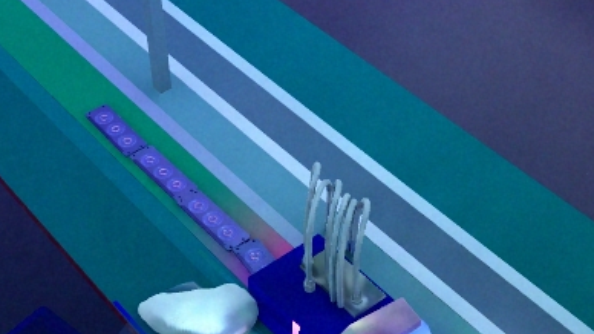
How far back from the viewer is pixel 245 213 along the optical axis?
2727 millimetres

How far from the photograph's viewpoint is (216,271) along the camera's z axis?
2584mm

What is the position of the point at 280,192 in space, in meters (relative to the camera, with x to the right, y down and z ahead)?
(-0.043, 0.067, 2.784)

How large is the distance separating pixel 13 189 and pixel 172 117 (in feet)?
1.642

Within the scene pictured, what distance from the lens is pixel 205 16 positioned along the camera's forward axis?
131.96 inches

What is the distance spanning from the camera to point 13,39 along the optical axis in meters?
3.273

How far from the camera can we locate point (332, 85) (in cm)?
310.1

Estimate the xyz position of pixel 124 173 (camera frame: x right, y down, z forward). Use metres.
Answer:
(-0.468, 0.019, 2.834)

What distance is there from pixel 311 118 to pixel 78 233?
0.746 meters

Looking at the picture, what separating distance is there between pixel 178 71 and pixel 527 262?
1189 mm

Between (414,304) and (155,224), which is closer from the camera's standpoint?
(414,304)

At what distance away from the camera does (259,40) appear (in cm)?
325.7

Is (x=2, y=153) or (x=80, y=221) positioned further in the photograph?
(x=2, y=153)

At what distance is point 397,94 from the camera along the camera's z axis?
3.069m

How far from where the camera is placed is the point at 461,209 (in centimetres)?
273.8

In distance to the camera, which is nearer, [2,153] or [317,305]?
[317,305]

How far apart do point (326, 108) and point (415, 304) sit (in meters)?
0.740

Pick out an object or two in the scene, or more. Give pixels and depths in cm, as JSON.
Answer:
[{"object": "green conveyor belt", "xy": [81, 85], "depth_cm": 310.8}]
